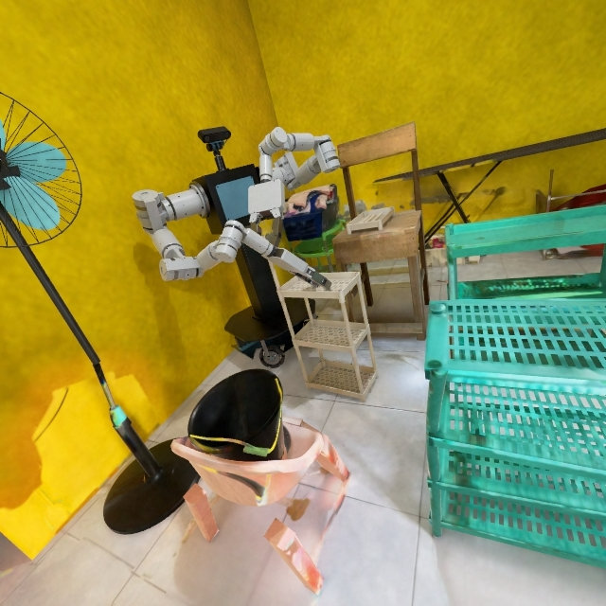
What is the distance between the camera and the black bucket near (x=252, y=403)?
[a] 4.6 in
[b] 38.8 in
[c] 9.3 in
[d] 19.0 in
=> b
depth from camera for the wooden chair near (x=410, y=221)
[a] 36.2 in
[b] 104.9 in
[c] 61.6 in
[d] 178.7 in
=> c
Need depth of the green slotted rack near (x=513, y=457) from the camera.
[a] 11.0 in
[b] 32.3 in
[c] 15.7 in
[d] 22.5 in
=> d
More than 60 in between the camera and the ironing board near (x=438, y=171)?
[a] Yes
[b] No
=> a
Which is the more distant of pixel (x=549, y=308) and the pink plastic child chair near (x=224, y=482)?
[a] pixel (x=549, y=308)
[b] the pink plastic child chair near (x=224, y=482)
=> b
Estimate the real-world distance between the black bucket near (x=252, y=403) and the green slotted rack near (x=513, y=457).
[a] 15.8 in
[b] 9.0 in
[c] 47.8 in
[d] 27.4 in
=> d
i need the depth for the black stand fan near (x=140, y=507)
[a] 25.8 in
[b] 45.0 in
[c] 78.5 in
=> b
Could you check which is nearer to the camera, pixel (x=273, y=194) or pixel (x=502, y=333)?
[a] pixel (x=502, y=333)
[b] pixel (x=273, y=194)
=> b
